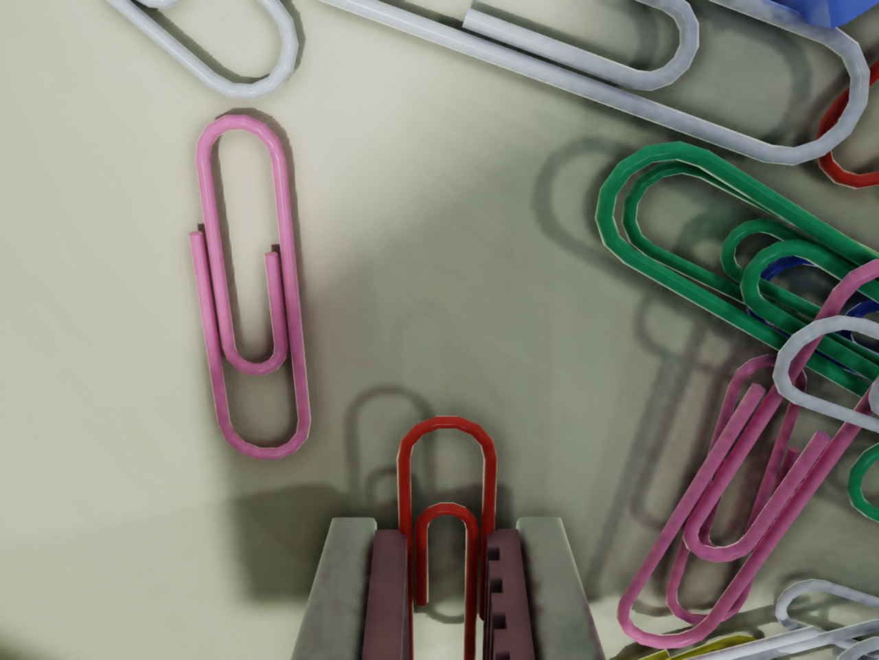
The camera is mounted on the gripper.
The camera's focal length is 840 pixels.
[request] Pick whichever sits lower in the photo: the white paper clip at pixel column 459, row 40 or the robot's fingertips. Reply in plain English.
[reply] In the photo, the robot's fingertips appear lower than the white paper clip at pixel column 459, row 40.
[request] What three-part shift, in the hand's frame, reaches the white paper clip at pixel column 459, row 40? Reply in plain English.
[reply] 0.1cm to the right, 5.3cm up and 0.6cm forward in the gripper frame.
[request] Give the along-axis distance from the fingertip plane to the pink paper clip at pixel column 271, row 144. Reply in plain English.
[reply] Something like 0.7cm.
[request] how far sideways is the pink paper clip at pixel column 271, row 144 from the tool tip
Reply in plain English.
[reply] That's 1.4cm to the left.
